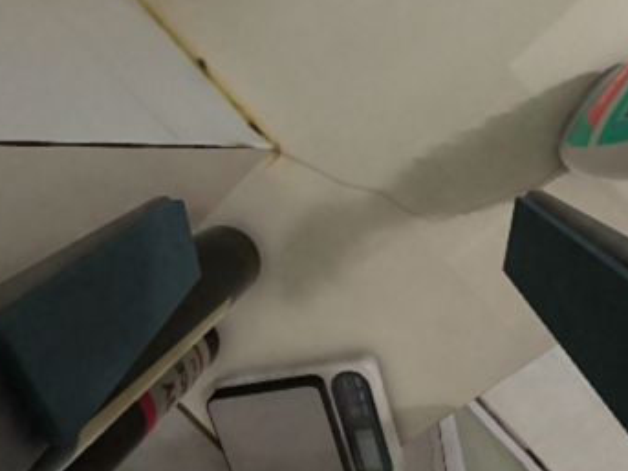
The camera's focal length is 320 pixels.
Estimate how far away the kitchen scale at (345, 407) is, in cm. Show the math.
Real size ≈ 16.7 cm
Edge pixels: (221, 447), (391, 420)
Size in pixels = √((391 - 221)² + (447 - 420)²) = 172 px
Depth = focal length × real size / size in pixels = 320 × 16.7 / 172 = 31.1 cm
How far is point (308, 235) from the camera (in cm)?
29.5
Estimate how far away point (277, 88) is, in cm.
27.4
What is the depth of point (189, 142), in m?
0.18
